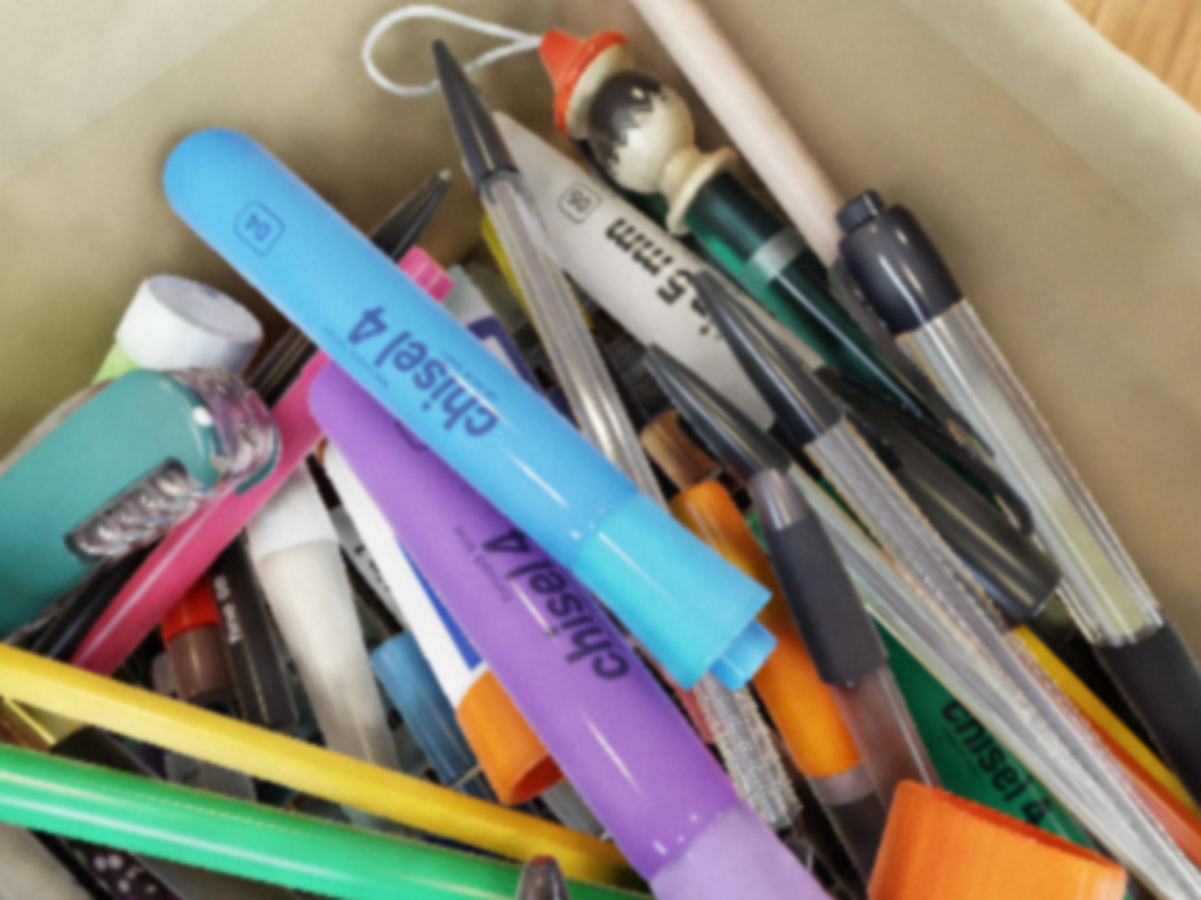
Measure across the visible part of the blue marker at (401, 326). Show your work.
Physical span: about 1.7 cm
Opposite edges: (355, 378), (430, 295)
Span in the image = sqrt((430 - 355)^2 + (378 - 295)^2) = 112 px
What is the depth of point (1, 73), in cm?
8.5
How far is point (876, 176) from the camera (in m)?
0.100
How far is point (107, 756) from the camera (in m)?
0.106
